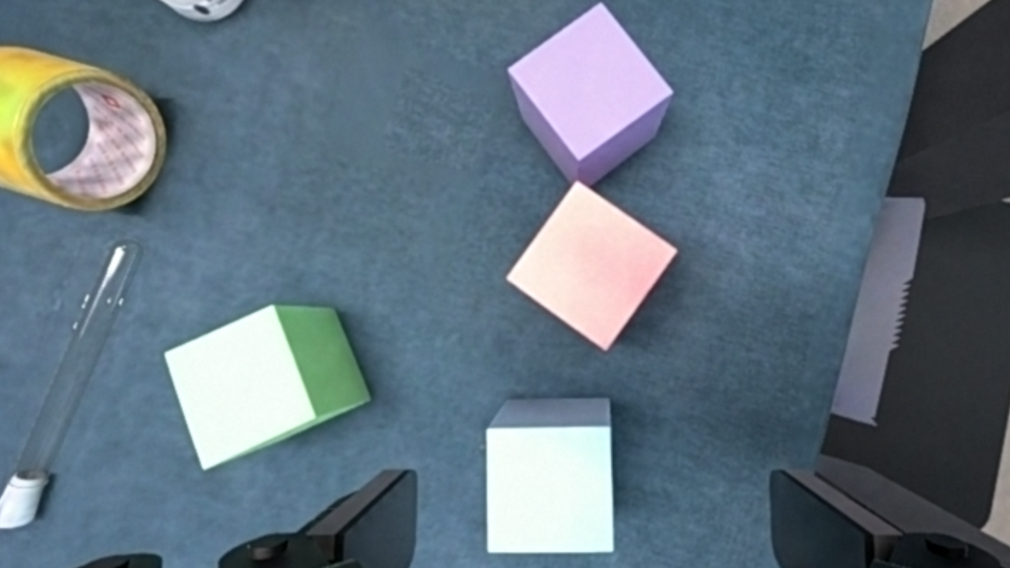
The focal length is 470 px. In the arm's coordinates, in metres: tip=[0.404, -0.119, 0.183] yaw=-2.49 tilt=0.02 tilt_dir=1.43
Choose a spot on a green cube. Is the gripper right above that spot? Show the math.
Green cube: pixel (221, 385)
Going straight down, the gripper lands at: (584, 377)
Offset right in the image: about -0.207 m
Offset up in the image: about 0.004 m
Image right, in the arm's axes = (cos(yaw), sin(yaw)) = (cos(-2.49), sin(-2.49)) = (-0.795, -0.606)
Image up, in the arm's axes = (-sin(yaw), cos(yaw)) = (0.606, -0.795)
Move = offset right * image right + offset up * image up = -0.207 * (-0.795, -0.606) + 0.004 * (0.606, -0.795) = (0.167, 0.122) m
New position = tip + move = (0.404, -0.119) + (0.167, 0.122) = (0.571, 0.003) m
Length of the move = sqrt(0.167^2 + 0.122^2) = 0.207 m
Lined up (within 0.02 m)? 0.207 >= 0.02, so no
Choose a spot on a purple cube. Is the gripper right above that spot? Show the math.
Purple cube: pixel (618, 97)
Going straight down, the gripper lands at: (584, 377)
Offset right in the image: about 0.019 m
Offset up in the image: about 0.172 m
Image right, in the arm's axes = (cos(yaw), sin(yaw)) = (cos(-2.49), sin(-2.49)) = (-0.795, -0.606)
Image up, in the arm's axes = (-sin(yaw), cos(yaw)) = (0.606, -0.795)
Move = offset right * image right + offset up * image up = 0.019 * (-0.795, -0.606) + 0.172 * (0.606, -0.795) = (0.089, -0.148) m
New position = tip + move = (0.404, -0.119) + (0.089, -0.148) = (0.493, -0.267) m
Length of the move = sqrt(0.089^2 + (-0.148)^2) = 0.173 m
Lined up (within 0.02 m)? 0.173 >= 0.02, so no
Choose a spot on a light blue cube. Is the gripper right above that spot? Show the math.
Light blue cube: pixel (534, 481)
Going straight down, the gripper lands at: (584, 377)
Offset right in the image: about -0.028 m
Offset up in the image: about -0.047 m
Image right, in the arm's axes = (cos(yaw), sin(yaw)) = (cos(-2.49), sin(-2.49)) = (-0.795, -0.606)
Image up, in the arm's axes = (-sin(yaw), cos(yaw)) = (0.606, -0.795)
Move = offset right * image right + offset up * image up = -0.028 * (-0.795, -0.606) + (-0.047) * (0.606, -0.795) = (-0.006, 0.054) m
New position = tip + move = (0.404, -0.119) + (-0.006, 0.054) = (0.398, -0.065) m
Length of the move = sqrt((-0.006)^2 + 0.054^2) = 0.054 m
Lined up (within 0.02 m)? 0.054 >= 0.02, so no
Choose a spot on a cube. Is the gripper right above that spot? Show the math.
Cube: pixel (596, 244)
Going straight down, the gripper lands at: (584, 377)
Offset right in the image: about 0.006 m
Offset up in the image: about 0.086 m
Image right, in the arm's axes = (cos(yaw), sin(yaw)) = (cos(-2.49), sin(-2.49)) = (-0.795, -0.606)
Image up, in the arm's axes = (-sin(yaw), cos(yaw)) = (0.606, -0.795)
Move = offset right * image right + offset up * image up = 0.006 * (-0.795, -0.606) + 0.086 * (0.606, -0.795) = (0.047, -0.072) m
New position = tip + move = (0.404, -0.119) + (0.047, -0.072) = (0.451, -0.191) m
Length of the move = sqrt(0.047^2 + (-0.072)^2) = 0.086 m
Lined up (within 0.02 m)? 0.086 >= 0.02, so no
